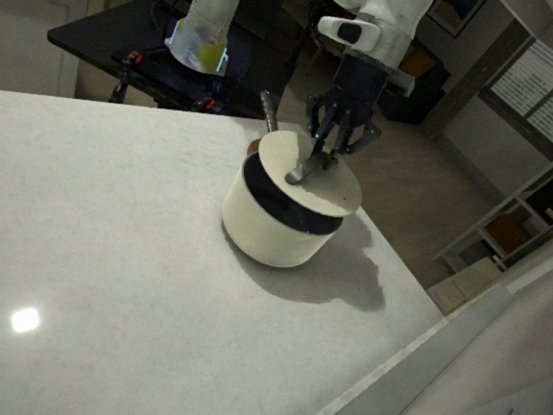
In this image, the depth of the cream lid at (275,157) is roughly 57.1cm.
Measured point to point, the spot at (261,144) and the cream lid at (275,157) are 3.1cm apart.
Checking the spot at (357,18) against the spot at (112,35), the one with less depth is the spot at (357,18).
Between the spot at (158,242) and the spot at (148,342), the more distant from the lens is the spot at (158,242).
The straight-line distance between the spot at (358,273) and the spot at (158,242) is 38.9cm.
